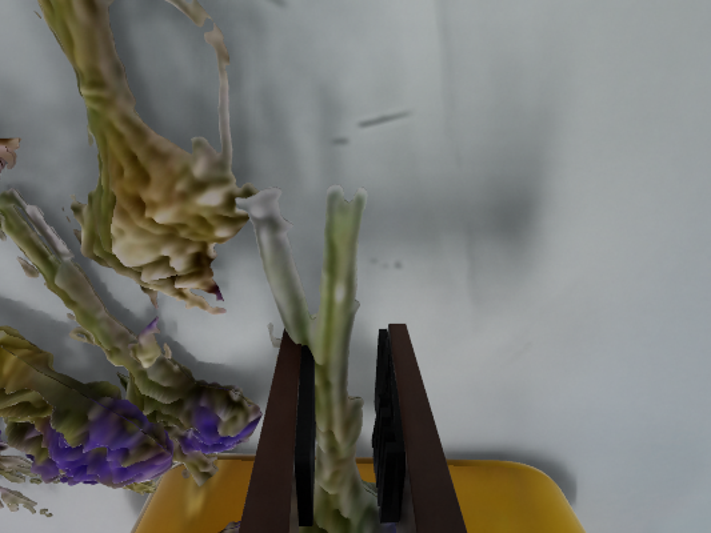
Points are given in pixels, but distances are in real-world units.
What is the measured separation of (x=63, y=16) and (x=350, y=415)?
0.123 m

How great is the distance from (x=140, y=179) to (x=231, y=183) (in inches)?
1.02

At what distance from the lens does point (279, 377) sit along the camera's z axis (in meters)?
0.107

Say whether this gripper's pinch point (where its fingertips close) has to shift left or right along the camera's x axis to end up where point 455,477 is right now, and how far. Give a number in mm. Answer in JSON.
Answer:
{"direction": "right", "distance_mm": 52}

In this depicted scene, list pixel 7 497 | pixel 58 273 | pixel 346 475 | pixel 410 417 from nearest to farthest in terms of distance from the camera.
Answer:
pixel 410 417 → pixel 346 475 → pixel 58 273 → pixel 7 497

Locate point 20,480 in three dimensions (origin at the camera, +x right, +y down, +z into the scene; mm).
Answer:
(-166, 106, 241)

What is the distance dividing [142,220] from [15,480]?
19.1 centimetres

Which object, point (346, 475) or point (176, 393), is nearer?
point (346, 475)

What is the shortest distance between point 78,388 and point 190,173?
0.099 meters

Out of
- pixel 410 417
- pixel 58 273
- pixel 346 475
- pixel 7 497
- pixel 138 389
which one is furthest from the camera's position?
pixel 7 497

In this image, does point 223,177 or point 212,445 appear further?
point 212,445

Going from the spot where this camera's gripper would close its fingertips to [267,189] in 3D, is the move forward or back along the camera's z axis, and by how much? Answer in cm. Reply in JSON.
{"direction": "back", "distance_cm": 2.9}

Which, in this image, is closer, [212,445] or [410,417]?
[410,417]

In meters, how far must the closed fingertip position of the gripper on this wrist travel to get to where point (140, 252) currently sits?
0.067

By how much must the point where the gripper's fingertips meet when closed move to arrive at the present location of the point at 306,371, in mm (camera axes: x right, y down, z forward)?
(-8, -2, -19)

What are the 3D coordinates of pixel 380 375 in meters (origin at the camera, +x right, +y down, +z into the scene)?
(0.006, 0.026, 0.119)

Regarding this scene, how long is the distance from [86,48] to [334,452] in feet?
0.409

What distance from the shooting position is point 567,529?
23.5 cm

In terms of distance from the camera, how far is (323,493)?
14.4 cm

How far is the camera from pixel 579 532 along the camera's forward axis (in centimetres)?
23.9

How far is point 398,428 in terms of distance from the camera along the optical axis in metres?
0.099

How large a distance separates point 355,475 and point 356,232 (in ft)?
0.258

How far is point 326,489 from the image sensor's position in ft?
0.460

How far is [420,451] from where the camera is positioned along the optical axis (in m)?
0.094

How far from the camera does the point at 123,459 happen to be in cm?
18.6

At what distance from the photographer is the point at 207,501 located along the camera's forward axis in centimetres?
22.8

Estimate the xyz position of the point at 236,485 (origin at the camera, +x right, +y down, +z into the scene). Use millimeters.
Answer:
(-57, 104, 237)
